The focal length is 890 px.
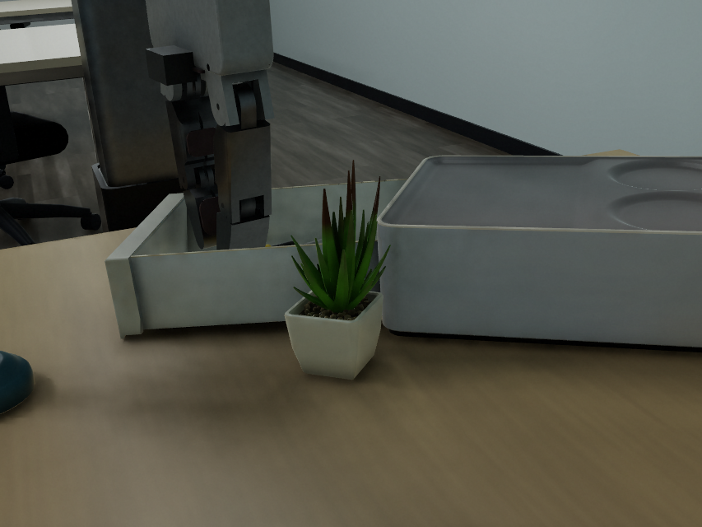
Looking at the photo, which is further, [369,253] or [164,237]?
[164,237]

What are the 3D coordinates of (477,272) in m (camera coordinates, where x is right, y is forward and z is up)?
(0.087, 0.608, -0.006)

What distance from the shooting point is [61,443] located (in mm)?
540

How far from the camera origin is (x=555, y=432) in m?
0.511

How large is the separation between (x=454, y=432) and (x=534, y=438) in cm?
4.6

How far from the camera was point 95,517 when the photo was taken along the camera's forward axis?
1.531 ft

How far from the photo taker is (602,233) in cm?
57.5

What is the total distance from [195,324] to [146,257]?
0.205ft

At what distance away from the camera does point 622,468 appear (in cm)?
47.3

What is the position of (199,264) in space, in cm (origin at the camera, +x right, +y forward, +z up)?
(-11.1, 65.3, -0.1)

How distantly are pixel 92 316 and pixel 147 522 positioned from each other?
0.297 meters

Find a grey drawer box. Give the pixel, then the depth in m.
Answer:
(598, 214), 0.611 m

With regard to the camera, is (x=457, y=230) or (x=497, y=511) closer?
(x=497, y=511)

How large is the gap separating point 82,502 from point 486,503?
0.216 meters

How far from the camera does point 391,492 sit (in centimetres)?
46.9

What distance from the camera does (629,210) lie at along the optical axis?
62.7 centimetres

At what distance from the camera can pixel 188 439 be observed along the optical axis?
534mm

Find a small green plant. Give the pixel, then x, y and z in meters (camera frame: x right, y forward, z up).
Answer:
(350, 324), at (0.000, 0.563, -0.039)

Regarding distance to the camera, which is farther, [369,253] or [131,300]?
[131,300]
